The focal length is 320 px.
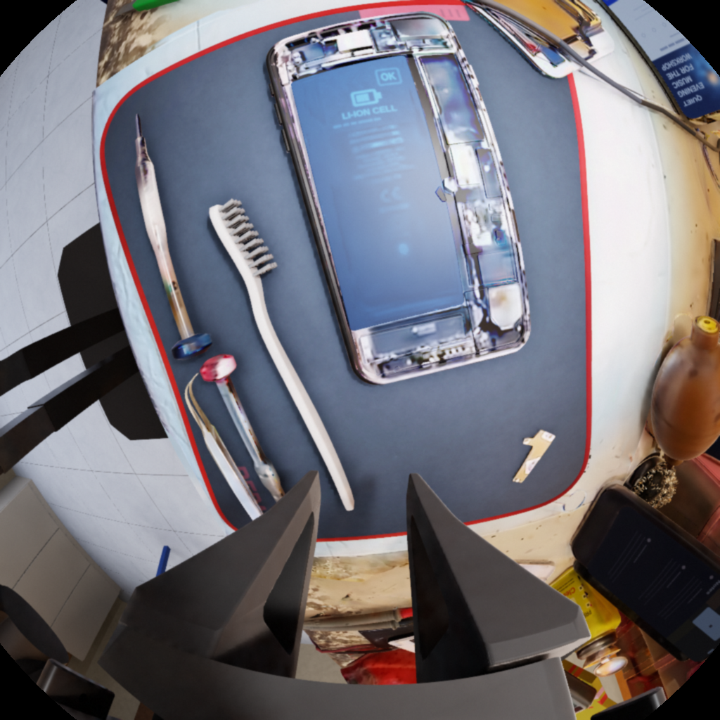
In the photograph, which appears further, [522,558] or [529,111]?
[522,558]

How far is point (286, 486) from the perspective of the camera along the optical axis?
16.3 cm

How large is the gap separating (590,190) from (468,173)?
6.5 cm

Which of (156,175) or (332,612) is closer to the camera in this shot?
(156,175)

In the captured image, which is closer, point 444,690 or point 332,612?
point 444,690

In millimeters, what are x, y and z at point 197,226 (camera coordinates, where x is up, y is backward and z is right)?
(57, -115, -70)

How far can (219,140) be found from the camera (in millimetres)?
101

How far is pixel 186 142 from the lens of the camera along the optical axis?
10.0 cm

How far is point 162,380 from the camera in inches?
5.75

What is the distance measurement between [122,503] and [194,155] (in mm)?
1904

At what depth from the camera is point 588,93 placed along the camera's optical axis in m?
0.083

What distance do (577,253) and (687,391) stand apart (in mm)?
93

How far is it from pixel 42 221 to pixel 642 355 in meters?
1.699

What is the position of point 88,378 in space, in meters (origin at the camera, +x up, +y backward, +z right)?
(-0.034, -0.420, -0.489)

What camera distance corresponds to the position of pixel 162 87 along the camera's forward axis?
0.288 feet

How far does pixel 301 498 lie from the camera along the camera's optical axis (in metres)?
0.081

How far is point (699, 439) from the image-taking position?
0.093m

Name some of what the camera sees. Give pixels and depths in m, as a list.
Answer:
- white toothbrush (221, 225): 0.104 m
- black phone (637, 533): 0.129 m
- tan flex cable (541, 440): 0.144 m
- blue capped screwdriver (183, 348): 0.115 m
- opened phone (356, 112): 0.092 m
- red capped screwdriver (225, 363): 0.123 m
